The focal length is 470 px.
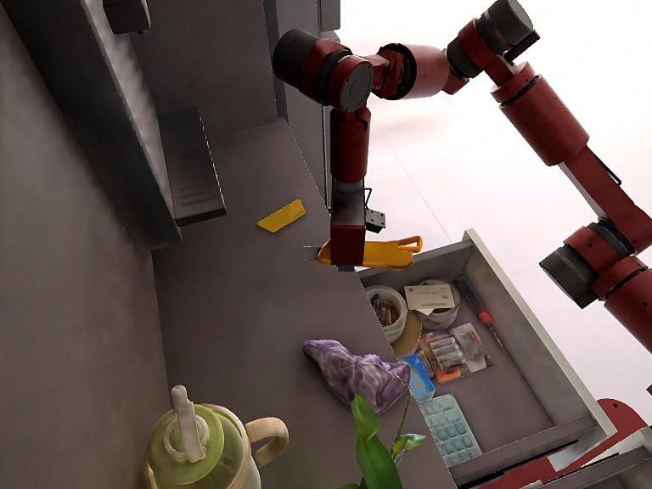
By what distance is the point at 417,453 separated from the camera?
0.63 meters

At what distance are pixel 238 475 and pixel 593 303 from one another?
6.040ft

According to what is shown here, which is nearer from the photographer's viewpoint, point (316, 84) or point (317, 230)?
point (316, 84)

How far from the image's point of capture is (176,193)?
771 millimetres

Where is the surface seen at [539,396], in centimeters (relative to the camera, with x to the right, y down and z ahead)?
(36.5, 25.9, 79.9)

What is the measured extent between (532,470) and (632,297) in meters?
0.71

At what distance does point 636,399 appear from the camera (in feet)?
5.36

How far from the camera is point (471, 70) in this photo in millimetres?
697

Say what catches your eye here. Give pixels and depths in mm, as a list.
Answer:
- green plant (373, 469): 420 mm
- small blister card (465, 333): 869 mm
- yellow utility knife (390, 250): 713 mm
- yellow flat scraper (295, 207): 916 mm

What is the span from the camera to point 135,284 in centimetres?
66.9

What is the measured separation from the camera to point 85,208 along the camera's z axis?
533 millimetres

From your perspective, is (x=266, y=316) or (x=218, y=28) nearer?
(x=266, y=316)

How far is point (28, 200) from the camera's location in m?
0.39

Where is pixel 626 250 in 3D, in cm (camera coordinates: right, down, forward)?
(47.3, 1.0, 73.6)

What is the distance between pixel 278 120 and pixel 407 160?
146.5cm

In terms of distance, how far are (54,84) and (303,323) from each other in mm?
470

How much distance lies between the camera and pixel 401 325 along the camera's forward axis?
80.0 cm

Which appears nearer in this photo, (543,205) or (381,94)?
(381,94)
